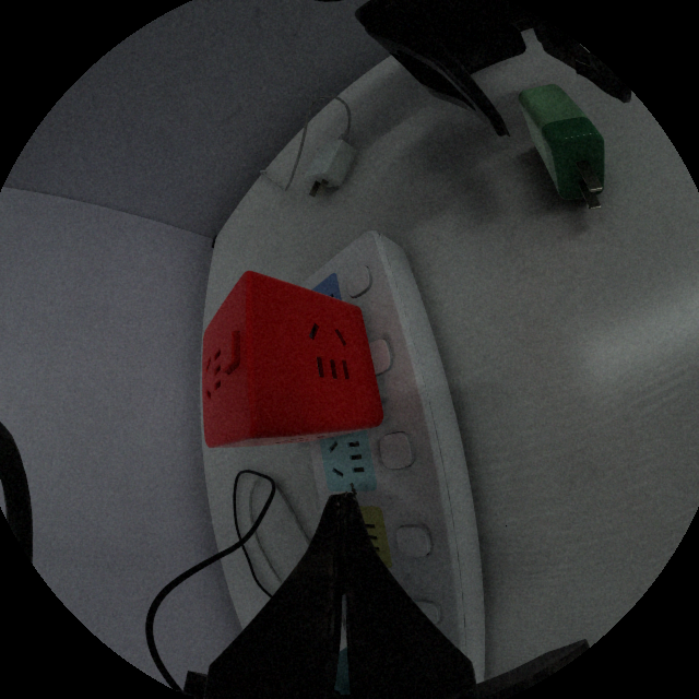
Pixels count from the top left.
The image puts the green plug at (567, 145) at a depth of 5cm.
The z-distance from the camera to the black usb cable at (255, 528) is 14cm.
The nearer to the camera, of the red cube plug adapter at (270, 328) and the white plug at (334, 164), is the red cube plug adapter.
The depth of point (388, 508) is 10cm.
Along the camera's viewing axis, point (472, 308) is 12cm out.
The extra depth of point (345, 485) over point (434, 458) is 3cm.
